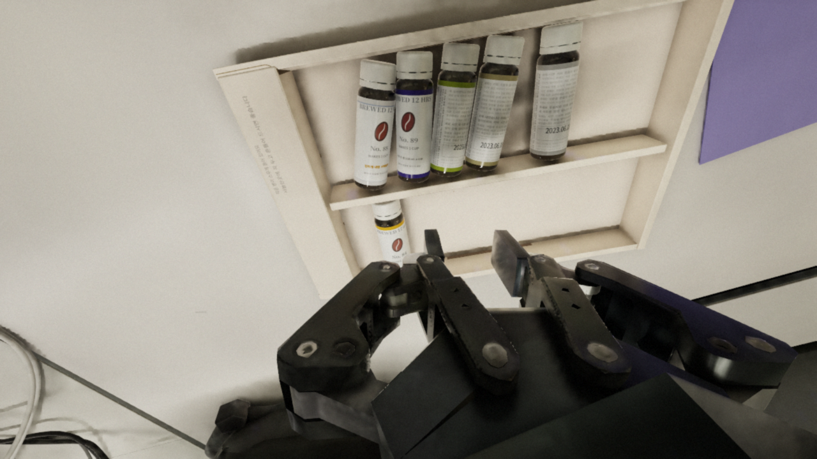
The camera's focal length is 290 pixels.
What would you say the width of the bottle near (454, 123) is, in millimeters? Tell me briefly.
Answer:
Close to 23 millimetres.
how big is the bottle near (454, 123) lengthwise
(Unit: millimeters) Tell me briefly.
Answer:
I'd put the bottle near (454, 123) at 63 millimetres.
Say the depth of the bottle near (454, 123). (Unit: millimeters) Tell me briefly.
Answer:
Estimated at 181 millimetres.
